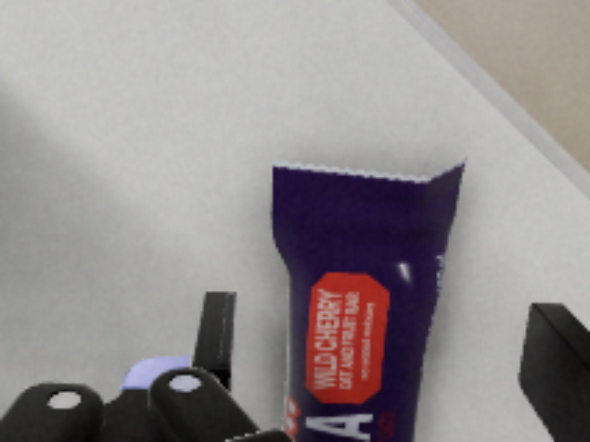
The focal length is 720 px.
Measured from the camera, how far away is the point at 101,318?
0.652ft

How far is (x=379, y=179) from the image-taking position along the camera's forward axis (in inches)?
6.80

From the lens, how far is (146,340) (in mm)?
202

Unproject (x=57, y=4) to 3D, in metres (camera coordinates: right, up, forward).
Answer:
(-0.058, 0.053, 0.172)

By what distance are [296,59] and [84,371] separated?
10.6cm

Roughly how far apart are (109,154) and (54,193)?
19mm

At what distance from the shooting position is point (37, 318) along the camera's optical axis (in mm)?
198

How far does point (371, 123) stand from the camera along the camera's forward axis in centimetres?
18.6

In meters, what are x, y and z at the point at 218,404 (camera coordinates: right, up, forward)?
(-0.012, -0.028, 0.110)

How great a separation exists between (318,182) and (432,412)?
84 mm

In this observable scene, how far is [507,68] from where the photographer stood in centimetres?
34.8

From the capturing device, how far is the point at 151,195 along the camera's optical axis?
189mm

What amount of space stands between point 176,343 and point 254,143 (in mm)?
62

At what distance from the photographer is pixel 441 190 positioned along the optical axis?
178 mm
